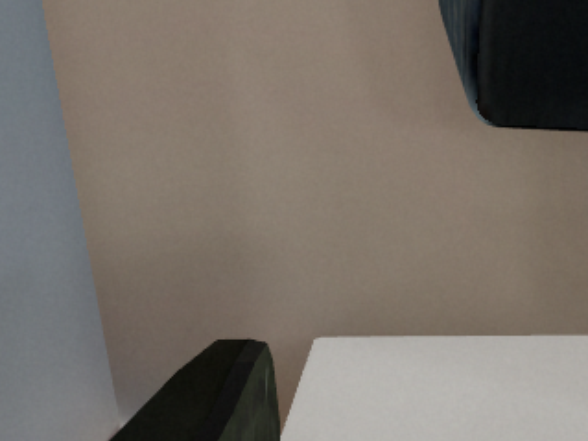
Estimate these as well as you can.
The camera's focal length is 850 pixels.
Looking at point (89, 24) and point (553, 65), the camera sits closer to point (553, 65).
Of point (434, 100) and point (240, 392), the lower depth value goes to point (240, 392).
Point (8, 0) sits 4.4 inches from the camera.
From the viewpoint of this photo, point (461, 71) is 4.0 inches away.
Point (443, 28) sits 4.4 inches from the camera.
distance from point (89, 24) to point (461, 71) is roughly 2.0 inches
